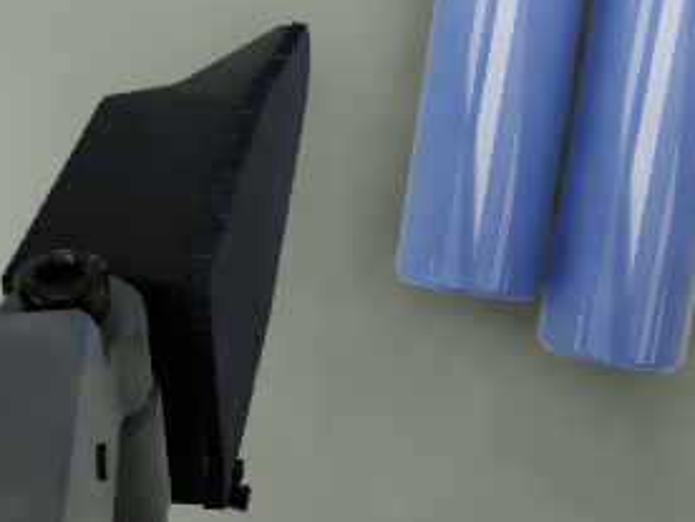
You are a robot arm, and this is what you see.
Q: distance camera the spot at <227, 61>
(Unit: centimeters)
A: 11.1cm
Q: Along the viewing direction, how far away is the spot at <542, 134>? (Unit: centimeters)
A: 13.9cm
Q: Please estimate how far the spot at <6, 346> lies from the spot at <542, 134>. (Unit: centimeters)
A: 9.2cm
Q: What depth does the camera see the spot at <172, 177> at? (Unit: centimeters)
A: 8.8cm
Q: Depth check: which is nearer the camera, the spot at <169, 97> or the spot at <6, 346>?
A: The spot at <6, 346>
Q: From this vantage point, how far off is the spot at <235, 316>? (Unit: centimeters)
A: 8.8cm
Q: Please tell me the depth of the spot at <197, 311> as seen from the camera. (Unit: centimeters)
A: 7.8cm
